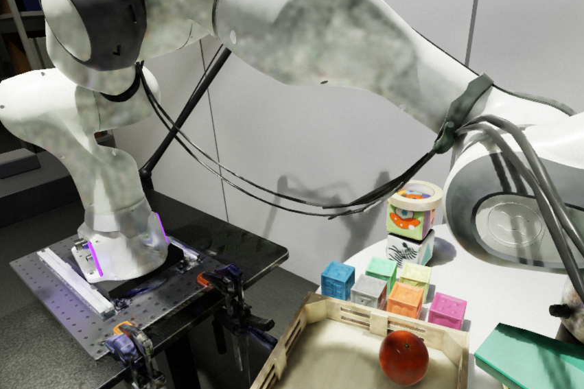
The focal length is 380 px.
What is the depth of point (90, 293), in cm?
74.3
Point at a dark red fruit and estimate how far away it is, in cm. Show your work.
Position in the image: (403, 362)
Edge pixels: (385, 375), (421, 340)
Span in the image = √((421 − 385)² + (375 − 340)²) = 50 px
True span ≈ 7.6 cm
Distance = focal length × true span ÷ span in the image = 380 × 7.6 ÷ 50 = 57.8 cm
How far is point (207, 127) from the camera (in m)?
2.014
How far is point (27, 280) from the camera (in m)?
0.822
